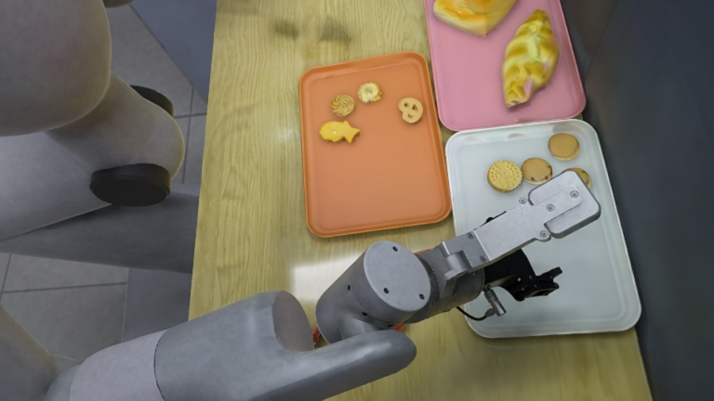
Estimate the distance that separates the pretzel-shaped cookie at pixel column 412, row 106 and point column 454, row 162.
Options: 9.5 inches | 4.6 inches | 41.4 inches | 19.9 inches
4.6 inches

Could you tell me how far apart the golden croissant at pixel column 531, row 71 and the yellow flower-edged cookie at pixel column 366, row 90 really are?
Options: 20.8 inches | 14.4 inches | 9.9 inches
9.9 inches

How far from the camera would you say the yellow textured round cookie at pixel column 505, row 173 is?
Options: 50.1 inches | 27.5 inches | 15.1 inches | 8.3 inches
27.5 inches

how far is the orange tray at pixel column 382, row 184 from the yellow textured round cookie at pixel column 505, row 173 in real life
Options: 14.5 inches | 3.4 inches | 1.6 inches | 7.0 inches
7.0 inches

